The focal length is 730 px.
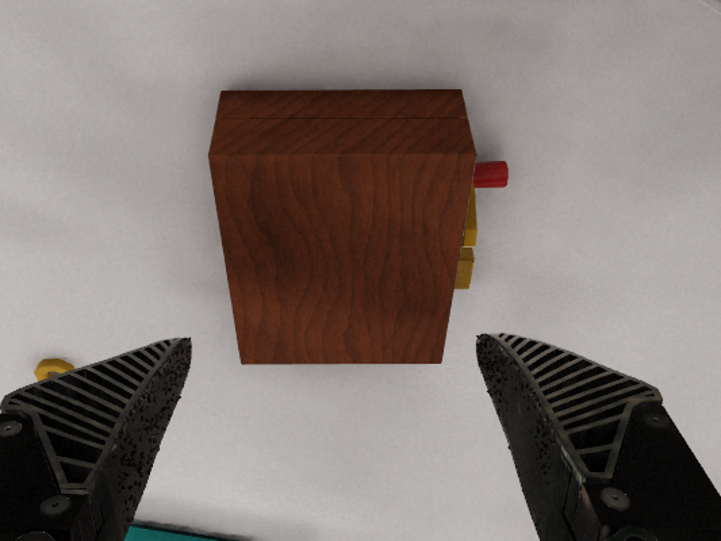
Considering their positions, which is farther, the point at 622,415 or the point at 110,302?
the point at 110,302

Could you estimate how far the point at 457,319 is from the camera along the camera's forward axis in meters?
0.255

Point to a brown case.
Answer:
(311, 236)

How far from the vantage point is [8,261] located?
0.751 ft

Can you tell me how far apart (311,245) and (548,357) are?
65 millimetres

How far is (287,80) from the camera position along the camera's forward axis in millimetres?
186

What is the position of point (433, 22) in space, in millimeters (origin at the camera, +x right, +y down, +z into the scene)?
(17, -59, 176)

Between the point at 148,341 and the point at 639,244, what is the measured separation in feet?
0.553

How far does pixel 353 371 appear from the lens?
0.275 metres

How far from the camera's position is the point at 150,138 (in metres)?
0.197

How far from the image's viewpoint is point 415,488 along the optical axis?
342mm

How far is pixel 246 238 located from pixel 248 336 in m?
0.039

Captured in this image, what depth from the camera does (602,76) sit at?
0.188m

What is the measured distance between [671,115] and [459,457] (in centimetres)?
18.0

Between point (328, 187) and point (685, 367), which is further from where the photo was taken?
point (685, 367)

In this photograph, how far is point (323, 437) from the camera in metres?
0.308

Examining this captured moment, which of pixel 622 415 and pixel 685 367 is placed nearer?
pixel 622 415

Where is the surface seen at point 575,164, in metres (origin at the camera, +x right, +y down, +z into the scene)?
(0.060, -0.030, 0.208)
